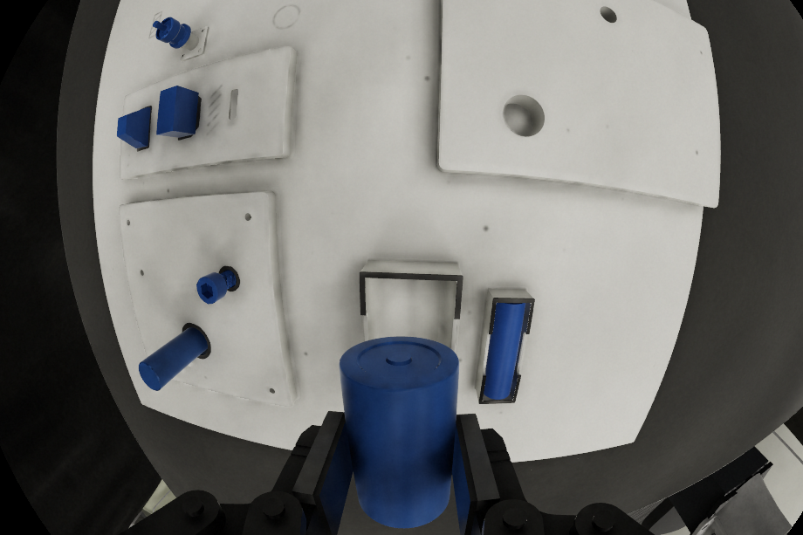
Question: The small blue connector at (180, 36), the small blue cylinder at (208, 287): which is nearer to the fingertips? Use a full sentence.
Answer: Out of the small blue connector at (180, 36) and the small blue cylinder at (208, 287), the TCP is closer to the small blue cylinder.

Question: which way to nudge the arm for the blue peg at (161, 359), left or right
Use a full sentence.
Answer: Relative to the end effector, the blue peg at (161, 359) falls on the left.

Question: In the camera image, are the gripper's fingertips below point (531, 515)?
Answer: No.

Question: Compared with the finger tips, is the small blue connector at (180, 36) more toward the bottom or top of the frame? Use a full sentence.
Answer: The small blue connector at (180, 36) is nearer the top of the frame than the finger tips.

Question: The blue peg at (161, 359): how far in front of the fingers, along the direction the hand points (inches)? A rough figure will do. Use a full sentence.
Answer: Along the gripper's pointing direction, the blue peg at (161, 359) lies ahead of the fingertips by 1 inch.

